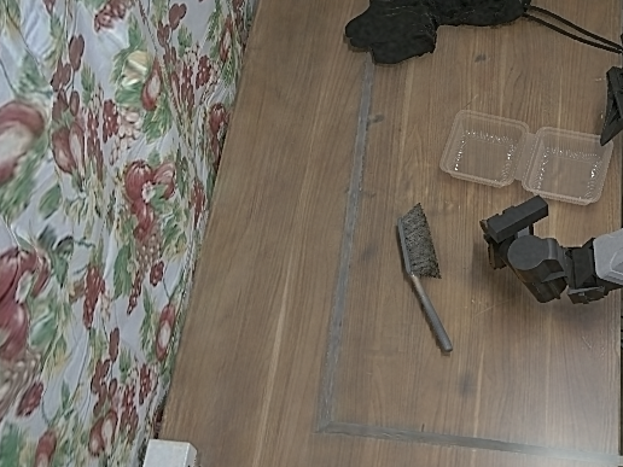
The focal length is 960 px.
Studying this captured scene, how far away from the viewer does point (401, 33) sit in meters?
1.873

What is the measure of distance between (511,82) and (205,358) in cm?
77.5

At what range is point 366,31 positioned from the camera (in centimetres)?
188.9

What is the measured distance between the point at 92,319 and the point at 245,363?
0.357 metres

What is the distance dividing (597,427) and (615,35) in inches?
30.91

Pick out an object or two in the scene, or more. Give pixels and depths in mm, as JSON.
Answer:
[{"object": "grey brush", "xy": [423, 252], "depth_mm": 1645}, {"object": "clear clamshell container", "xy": [557, 174], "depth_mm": 1714}]

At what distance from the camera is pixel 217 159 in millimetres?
1918

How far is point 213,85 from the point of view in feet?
6.013

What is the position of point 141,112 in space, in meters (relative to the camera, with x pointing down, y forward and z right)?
(-0.181, 1.453, -0.255)

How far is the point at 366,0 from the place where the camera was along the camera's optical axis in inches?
78.31

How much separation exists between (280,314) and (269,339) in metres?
0.050

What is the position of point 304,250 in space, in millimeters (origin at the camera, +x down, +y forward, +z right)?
(30, 1719, -12)

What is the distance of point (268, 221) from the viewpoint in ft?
5.778

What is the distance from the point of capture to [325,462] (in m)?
1.522

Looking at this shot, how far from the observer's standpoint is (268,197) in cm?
178.7
